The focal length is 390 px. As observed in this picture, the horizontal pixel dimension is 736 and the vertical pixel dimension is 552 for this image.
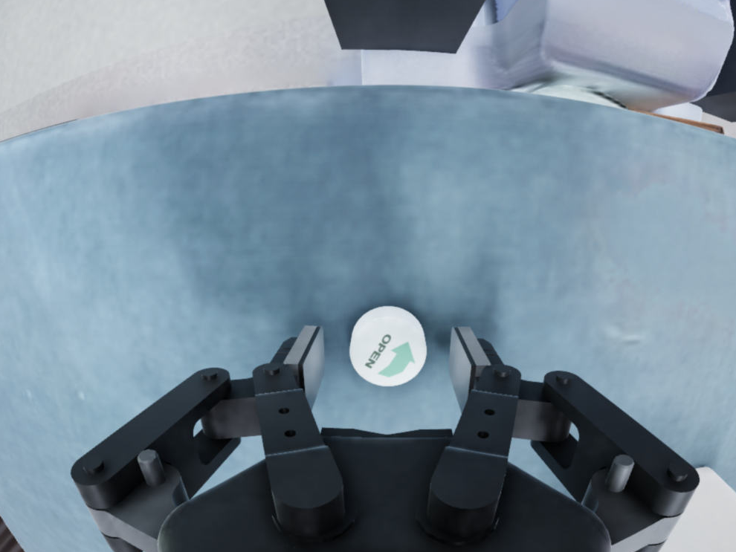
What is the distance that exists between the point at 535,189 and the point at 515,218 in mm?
16

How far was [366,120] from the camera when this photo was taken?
15.0cm

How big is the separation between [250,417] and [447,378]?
3.86 inches

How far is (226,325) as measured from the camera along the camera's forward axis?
0.17 m

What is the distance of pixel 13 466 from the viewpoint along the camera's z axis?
222 millimetres

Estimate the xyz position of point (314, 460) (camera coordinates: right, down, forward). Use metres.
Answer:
(-0.009, 0.033, 0.064)

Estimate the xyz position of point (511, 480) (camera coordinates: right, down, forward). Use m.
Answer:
(0.028, 0.041, 0.067)

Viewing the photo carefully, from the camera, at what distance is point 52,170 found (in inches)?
6.28

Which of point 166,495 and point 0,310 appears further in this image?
point 0,310

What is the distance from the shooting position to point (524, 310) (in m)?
0.17

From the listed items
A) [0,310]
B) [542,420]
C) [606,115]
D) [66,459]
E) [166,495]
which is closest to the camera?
[166,495]

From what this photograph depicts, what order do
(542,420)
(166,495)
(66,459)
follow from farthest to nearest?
(66,459)
(542,420)
(166,495)

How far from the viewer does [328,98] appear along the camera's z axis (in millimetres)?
148

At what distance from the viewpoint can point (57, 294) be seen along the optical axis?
0.18 metres

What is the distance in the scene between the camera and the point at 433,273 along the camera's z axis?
163 mm

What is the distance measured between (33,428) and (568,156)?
38.1 centimetres

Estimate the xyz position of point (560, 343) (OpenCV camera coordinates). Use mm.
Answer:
(90, 32, 168)

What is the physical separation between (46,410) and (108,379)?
0.08 meters

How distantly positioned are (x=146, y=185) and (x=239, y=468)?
15.7cm

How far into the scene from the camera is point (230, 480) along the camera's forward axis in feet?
0.23

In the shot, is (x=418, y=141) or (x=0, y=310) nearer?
(x=418, y=141)

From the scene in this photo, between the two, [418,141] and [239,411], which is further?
[418,141]

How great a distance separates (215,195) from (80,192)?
3.22 inches
